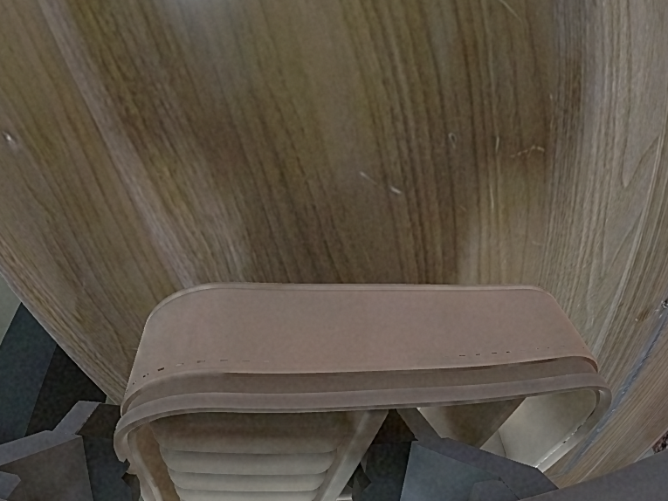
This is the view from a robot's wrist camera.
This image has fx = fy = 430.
1. Estimate the distance from the camera to the spot at column 210, row 443. In mm, please.
The spot at column 210, row 443 has a depth from the camera of 67 millimetres.
2. Is the spot at column 148, row 257 located more distant from the camera compared to the spot at column 24, row 65? Answer yes or no.
Yes.
3. Where along the depth axis is the spot at column 311, row 122, counting from the camera (mm)?
Seen from the camera, the spot at column 311, row 122 lies at a depth of 170 millimetres.
